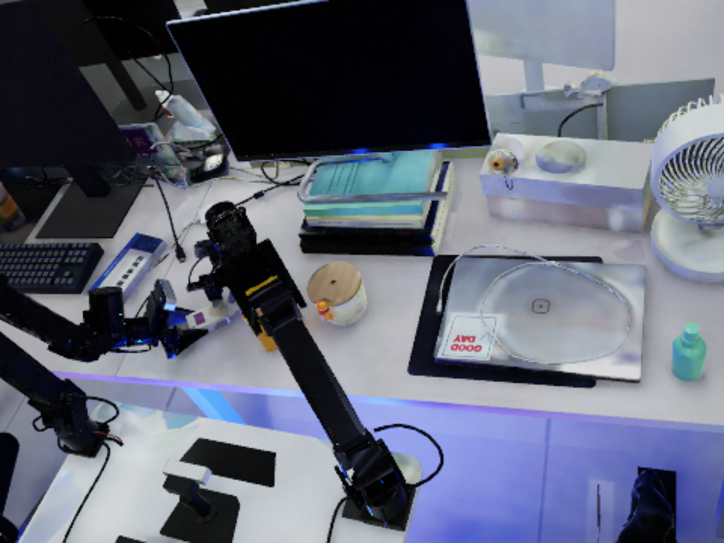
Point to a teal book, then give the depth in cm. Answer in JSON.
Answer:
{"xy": [379, 178], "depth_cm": 143.2}

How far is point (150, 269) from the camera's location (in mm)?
1594

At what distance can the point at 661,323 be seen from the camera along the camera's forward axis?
1161 millimetres

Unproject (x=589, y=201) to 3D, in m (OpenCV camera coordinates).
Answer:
(0.406, -0.126, 1.267)

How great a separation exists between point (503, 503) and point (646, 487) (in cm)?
59.0

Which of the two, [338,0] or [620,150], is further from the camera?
[620,150]

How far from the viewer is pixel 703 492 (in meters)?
1.68

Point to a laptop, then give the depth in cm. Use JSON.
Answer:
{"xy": [593, 322], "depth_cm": 117.0}

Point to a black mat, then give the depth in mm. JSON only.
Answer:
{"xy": [426, 361], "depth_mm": 1235}

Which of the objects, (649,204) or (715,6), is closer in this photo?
(649,204)

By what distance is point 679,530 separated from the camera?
1.65 m

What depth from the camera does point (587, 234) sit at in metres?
1.32

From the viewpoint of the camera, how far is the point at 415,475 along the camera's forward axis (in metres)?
1.11

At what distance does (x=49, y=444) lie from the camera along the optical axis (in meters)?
2.33

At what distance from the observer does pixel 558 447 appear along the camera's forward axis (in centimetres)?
185.0

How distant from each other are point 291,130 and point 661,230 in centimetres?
69.8

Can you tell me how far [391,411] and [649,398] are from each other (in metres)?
1.05

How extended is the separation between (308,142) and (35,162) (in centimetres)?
76.4

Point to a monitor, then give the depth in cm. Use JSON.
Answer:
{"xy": [346, 68], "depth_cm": 122.1}

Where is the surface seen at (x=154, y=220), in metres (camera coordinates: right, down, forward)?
(-0.503, -0.123, 1.707)

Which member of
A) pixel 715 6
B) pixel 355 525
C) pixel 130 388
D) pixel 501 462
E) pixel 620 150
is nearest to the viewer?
pixel 355 525
